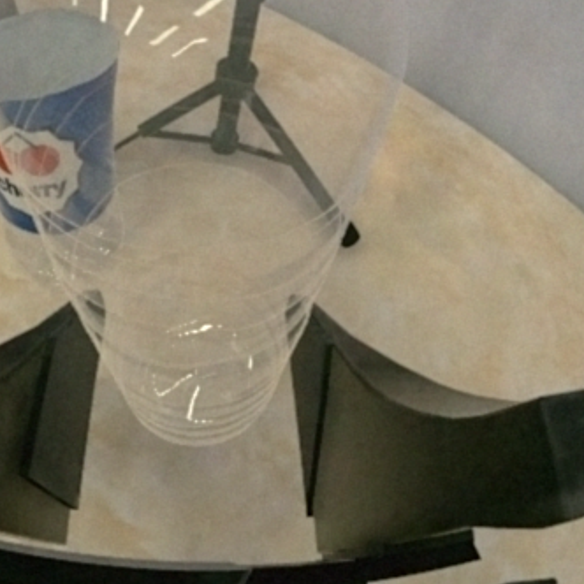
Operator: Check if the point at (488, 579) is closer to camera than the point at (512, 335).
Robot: yes
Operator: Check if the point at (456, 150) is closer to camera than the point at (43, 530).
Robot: no
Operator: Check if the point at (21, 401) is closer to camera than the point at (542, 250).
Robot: yes
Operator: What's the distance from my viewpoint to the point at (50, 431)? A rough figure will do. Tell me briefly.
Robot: About 9 cm.
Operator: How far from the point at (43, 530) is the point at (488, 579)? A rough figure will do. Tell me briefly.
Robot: My estimate is 24 cm.
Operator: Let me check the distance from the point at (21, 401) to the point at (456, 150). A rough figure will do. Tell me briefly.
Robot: That's roughly 41 cm.
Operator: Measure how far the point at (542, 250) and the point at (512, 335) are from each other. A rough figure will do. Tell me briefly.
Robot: Looks like 10 cm.
